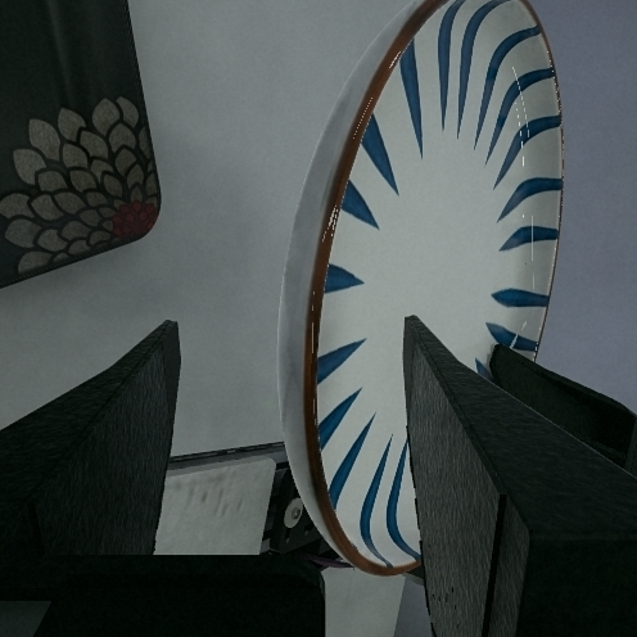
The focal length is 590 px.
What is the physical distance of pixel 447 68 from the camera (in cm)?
18.7

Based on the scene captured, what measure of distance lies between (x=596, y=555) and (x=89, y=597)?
0.197 ft

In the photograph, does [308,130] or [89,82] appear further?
[308,130]

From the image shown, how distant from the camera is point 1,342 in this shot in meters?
0.28

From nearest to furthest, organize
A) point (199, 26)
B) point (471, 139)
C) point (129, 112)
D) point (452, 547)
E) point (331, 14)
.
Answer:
1. point (452, 547)
2. point (471, 139)
3. point (129, 112)
4. point (199, 26)
5. point (331, 14)

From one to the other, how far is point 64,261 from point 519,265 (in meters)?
0.21

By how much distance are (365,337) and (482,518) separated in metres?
0.09

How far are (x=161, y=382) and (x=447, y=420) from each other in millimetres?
63

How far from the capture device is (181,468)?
15.77 inches

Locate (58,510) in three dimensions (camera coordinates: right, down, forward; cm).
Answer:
(-3.8, 2.8, 8.5)

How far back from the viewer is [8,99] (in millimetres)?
253

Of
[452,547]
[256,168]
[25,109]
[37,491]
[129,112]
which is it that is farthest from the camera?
[256,168]

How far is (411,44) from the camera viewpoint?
0.17m

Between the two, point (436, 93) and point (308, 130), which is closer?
point (436, 93)

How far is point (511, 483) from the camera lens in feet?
0.27

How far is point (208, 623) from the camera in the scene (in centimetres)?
6.2

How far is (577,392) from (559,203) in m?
0.09

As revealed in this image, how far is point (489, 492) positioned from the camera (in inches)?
3.27

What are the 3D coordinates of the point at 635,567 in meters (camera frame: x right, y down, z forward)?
(0.039, 0.031, 0.073)

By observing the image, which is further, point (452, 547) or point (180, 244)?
point (180, 244)

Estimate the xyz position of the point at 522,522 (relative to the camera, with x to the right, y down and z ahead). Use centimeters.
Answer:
(2.6, 2.6, 7.4)

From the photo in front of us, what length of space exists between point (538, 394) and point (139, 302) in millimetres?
224

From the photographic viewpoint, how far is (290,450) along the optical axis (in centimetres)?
14.5
